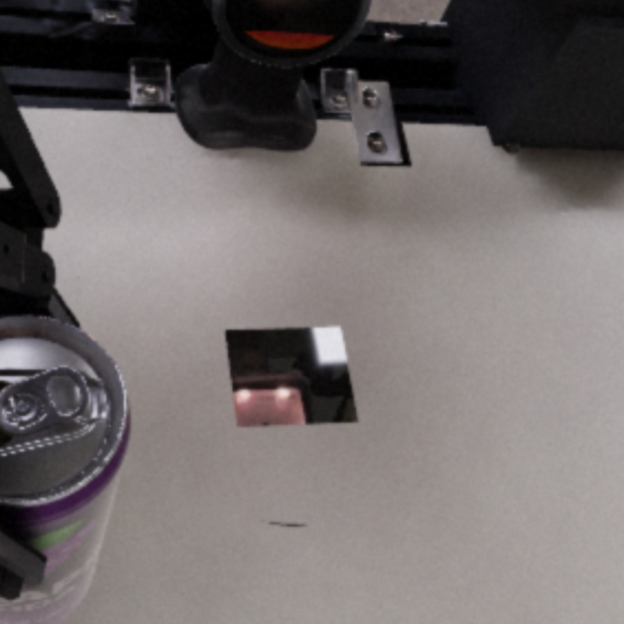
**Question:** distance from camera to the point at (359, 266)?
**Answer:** about 55.0 cm

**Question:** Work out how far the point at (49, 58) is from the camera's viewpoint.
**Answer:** about 60.4 cm

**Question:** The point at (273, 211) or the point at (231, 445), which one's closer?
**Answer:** the point at (231, 445)

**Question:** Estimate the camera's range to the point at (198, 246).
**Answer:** about 52.4 cm

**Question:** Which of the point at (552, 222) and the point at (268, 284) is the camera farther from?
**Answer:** the point at (552, 222)

